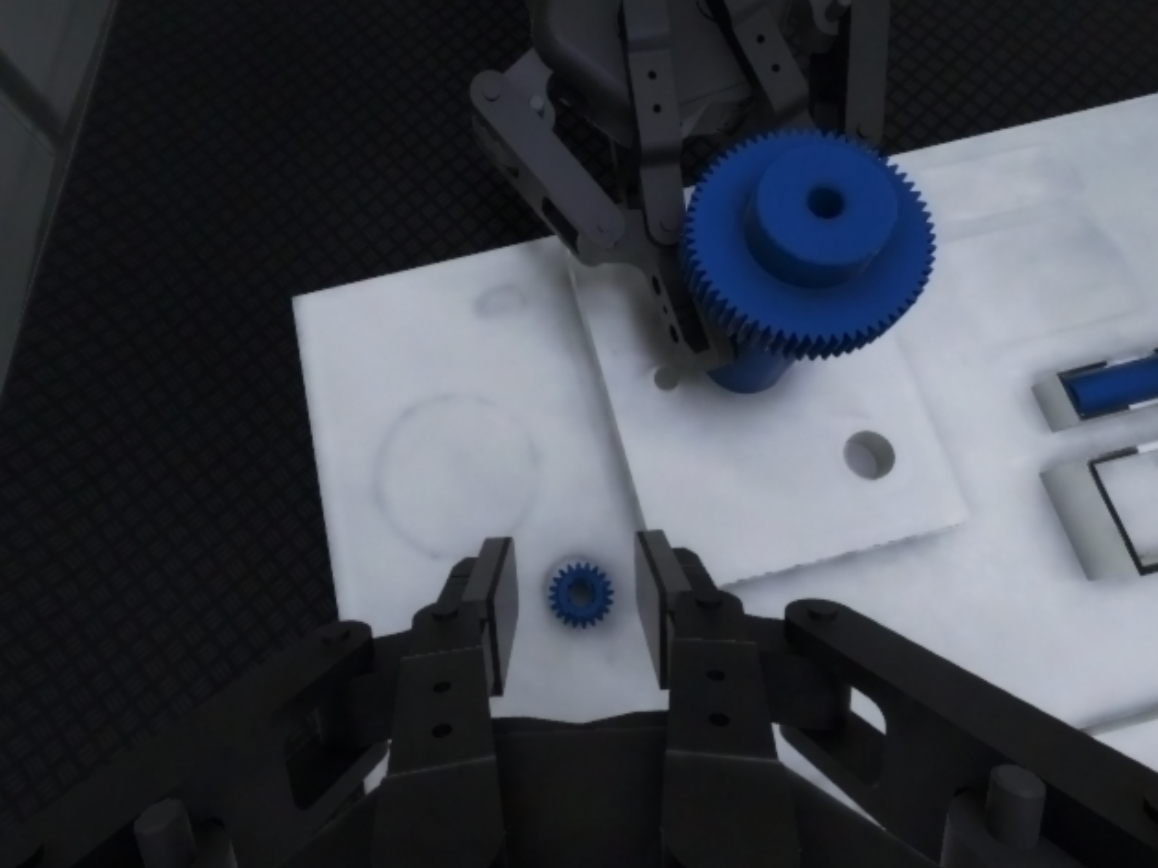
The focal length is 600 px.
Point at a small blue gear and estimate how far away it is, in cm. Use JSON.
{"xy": [568, 615], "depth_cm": 20.2}
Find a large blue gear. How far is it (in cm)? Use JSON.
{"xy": [798, 262], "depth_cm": 14.1}
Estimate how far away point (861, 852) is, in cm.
6.1
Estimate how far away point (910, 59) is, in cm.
27.3
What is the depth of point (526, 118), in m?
0.171
